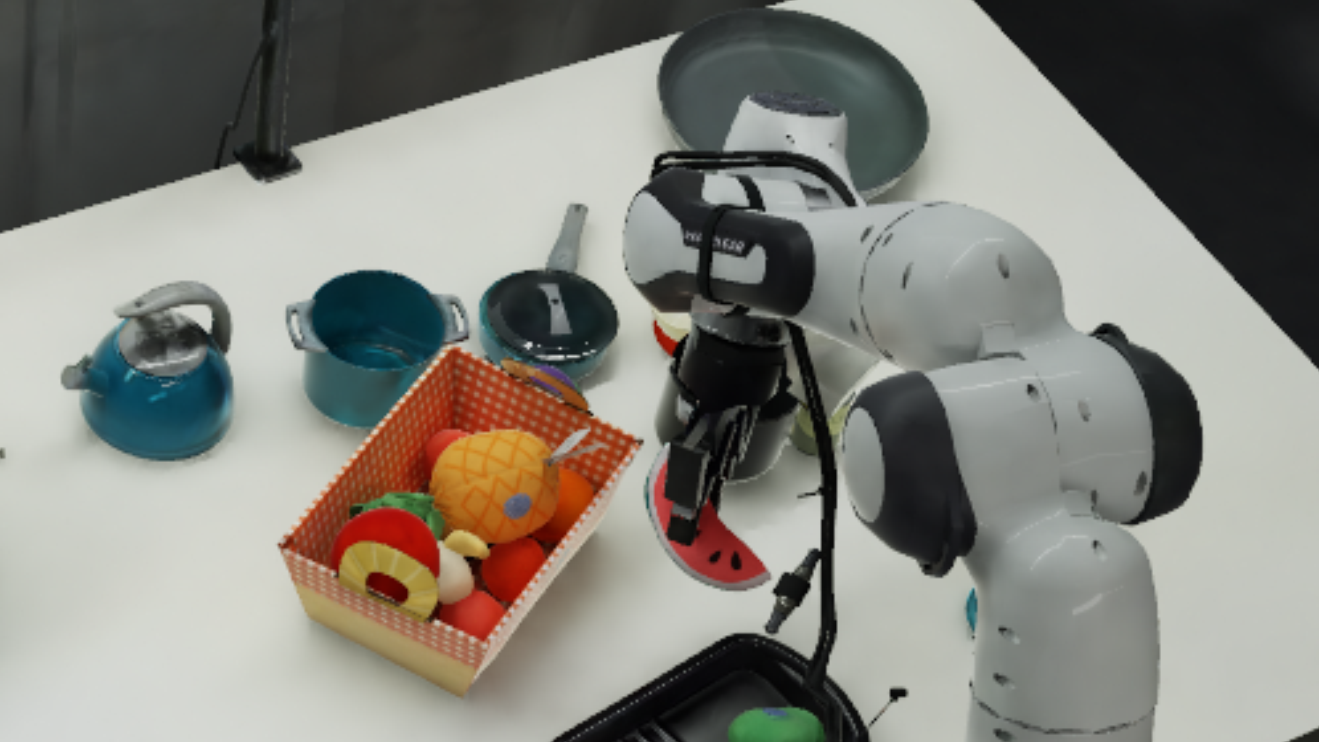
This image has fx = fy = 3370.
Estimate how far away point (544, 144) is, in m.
3.005
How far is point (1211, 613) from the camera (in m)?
2.782
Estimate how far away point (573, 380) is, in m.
2.817
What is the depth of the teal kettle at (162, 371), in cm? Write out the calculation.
Real span ~ 13.8 cm
Opposite edges: (61, 375), (229, 369)
Apparent span = sqrt((229 - 61)**2 + (375 - 369)**2) = 168 px
Depth = focal length * real span / apparent span = 3370 * 13.8 / 168 = 276.8 cm
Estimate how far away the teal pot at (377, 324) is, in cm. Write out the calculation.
Real span ~ 12.9 cm
Opposite edges: (305, 392), (418, 282)
Apparent span = sqrt((418 - 305)**2 + (392 - 282)**2) = 158 px
Depth = focal length * real span / apparent span = 3370 * 12.9 / 158 = 275.1 cm
